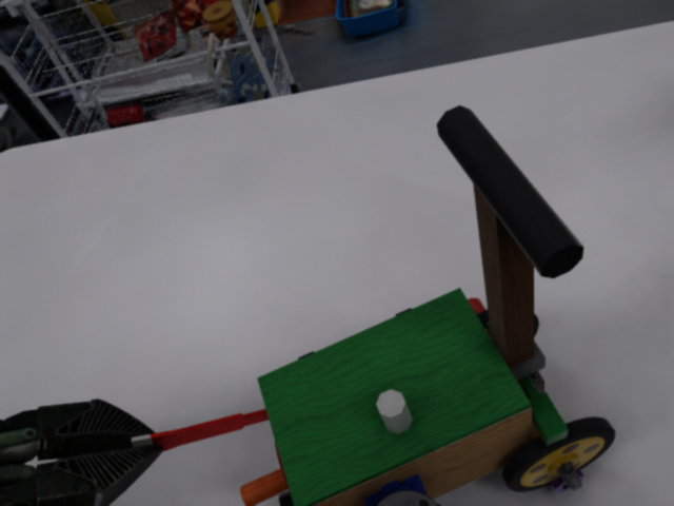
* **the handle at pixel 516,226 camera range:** 10 in
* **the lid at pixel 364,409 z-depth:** 15 in
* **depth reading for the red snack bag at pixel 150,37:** 67 in
